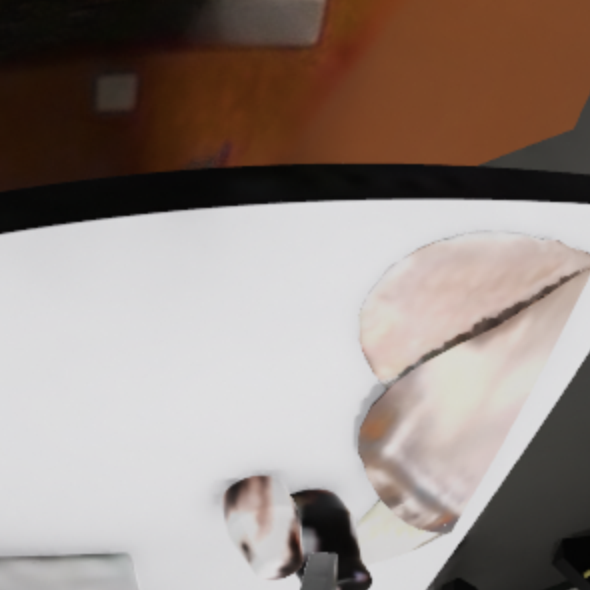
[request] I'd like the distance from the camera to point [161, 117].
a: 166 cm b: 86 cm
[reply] b
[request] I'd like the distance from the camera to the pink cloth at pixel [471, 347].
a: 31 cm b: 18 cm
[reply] a
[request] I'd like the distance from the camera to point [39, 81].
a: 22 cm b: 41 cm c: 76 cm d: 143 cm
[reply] c
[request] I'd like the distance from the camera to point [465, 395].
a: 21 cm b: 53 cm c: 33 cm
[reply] c
